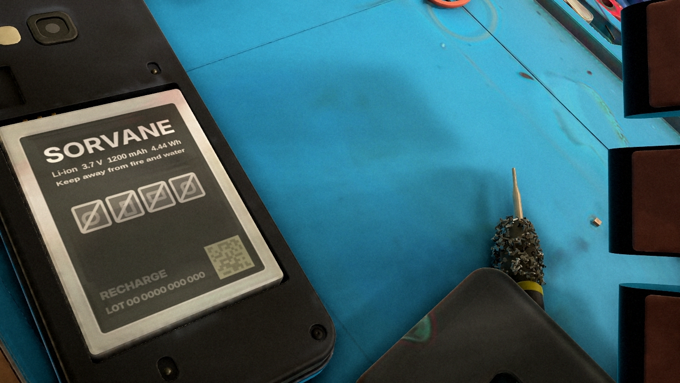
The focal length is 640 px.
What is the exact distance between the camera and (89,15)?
0.523 feet

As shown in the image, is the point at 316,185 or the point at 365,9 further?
the point at 365,9

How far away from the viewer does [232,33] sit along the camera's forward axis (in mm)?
188

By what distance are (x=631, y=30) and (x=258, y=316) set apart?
0.108 metres

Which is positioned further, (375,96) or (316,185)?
(375,96)

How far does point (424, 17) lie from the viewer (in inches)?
8.71

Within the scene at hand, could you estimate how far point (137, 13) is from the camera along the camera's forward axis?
0.165 metres

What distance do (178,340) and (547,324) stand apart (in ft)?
0.269

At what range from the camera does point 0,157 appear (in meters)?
0.131

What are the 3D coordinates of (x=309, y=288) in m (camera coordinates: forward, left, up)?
(0.136, 0.006, -0.021)

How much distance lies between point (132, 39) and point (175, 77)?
15 mm

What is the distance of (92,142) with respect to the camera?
0.456 ft

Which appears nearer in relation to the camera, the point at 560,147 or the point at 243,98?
the point at 243,98

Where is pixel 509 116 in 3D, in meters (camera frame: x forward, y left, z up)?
(0.206, -0.055, 0.024)

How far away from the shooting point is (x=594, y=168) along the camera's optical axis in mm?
205

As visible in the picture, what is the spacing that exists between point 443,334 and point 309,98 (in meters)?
0.080

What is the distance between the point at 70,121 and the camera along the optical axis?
5.52 inches
